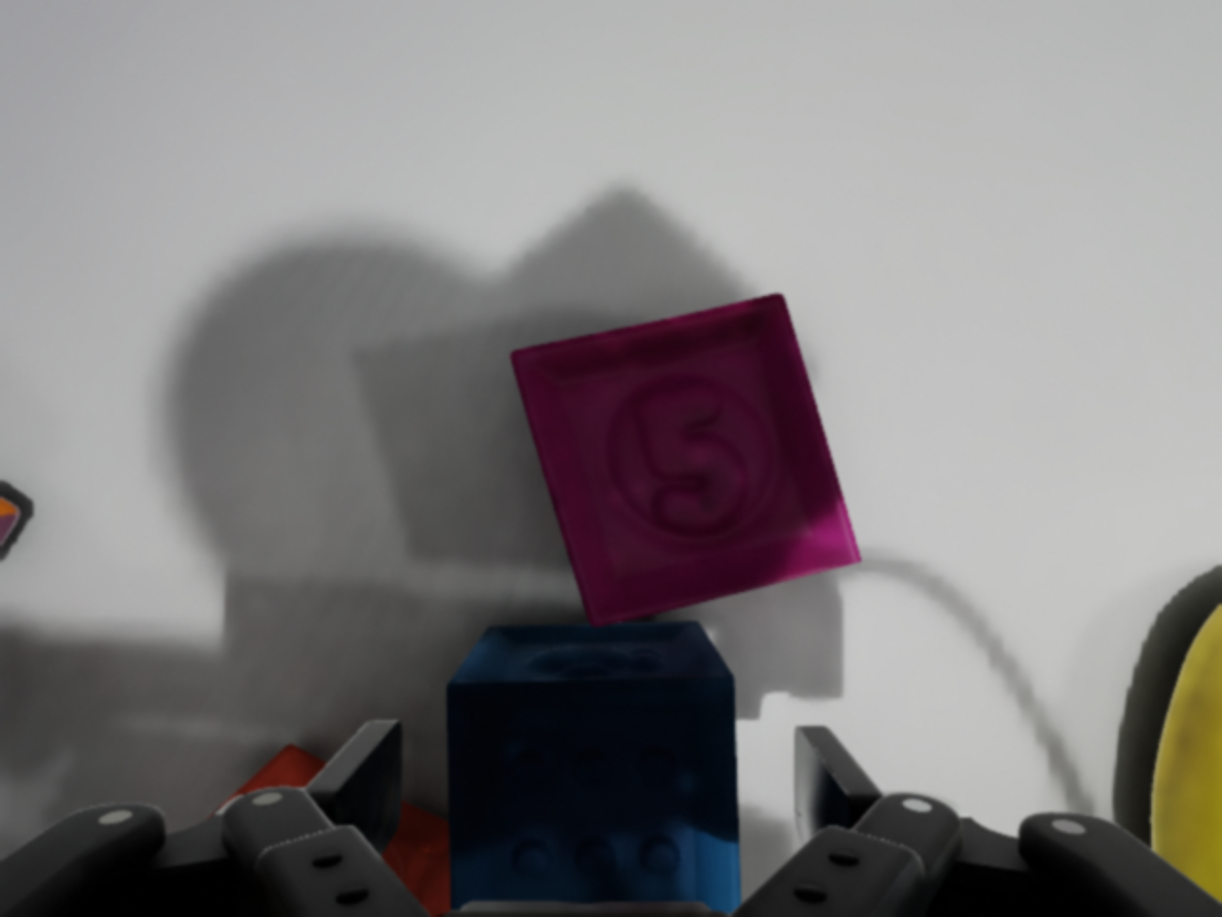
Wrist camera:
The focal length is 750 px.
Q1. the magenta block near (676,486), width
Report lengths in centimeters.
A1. 5.4

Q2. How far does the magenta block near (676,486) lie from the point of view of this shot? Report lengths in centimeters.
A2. 14.6

